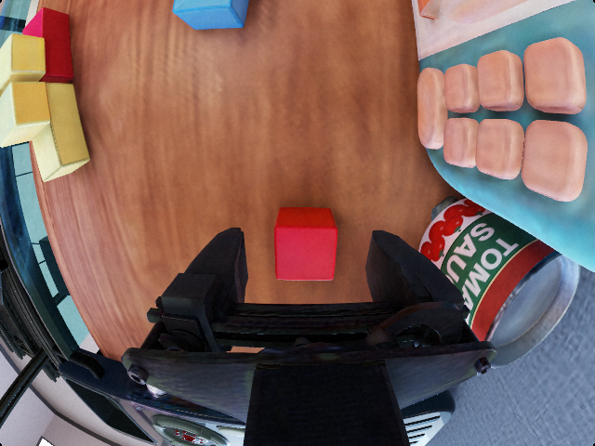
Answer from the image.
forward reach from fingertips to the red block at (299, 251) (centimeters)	1
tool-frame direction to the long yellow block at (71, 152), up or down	up
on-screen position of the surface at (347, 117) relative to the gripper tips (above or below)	above
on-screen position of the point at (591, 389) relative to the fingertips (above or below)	below
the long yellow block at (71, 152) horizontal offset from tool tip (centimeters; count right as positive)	-15
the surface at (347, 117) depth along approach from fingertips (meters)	0.04
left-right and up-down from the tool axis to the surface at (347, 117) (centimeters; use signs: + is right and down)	[2, -6]
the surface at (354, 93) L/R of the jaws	right
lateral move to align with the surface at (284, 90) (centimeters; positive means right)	-1
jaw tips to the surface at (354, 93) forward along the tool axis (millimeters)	37
